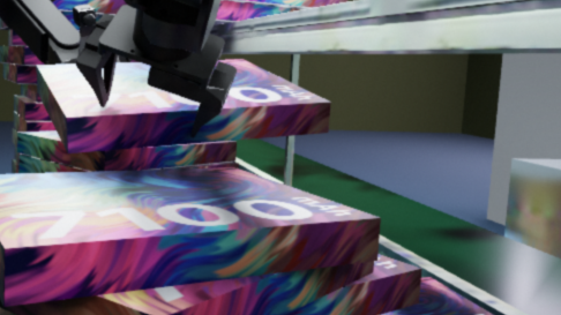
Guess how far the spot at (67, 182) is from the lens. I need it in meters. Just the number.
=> 0.606
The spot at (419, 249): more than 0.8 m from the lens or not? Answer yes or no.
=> Yes.
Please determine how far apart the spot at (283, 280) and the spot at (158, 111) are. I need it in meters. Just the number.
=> 0.246
